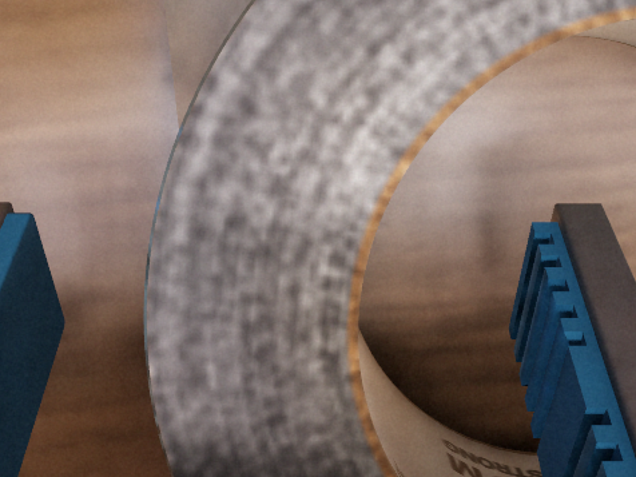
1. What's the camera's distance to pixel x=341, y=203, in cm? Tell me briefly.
In this image, the depth of pixel x=341, y=203 is roughly 10.0 cm.
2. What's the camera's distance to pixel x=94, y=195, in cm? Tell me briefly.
In this image, the depth of pixel x=94, y=195 is roughly 14.9 cm.
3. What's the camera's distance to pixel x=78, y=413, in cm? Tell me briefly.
In this image, the depth of pixel x=78, y=413 is roughly 15.7 cm.
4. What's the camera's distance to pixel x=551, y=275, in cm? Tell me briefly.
In this image, the depth of pixel x=551, y=275 is roughly 9.7 cm.
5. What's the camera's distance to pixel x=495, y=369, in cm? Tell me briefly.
In this image, the depth of pixel x=495, y=369 is roughly 15.5 cm.
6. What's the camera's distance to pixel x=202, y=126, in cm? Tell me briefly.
In this image, the depth of pixel x=202, y=126 is roughly 9.8 cm.
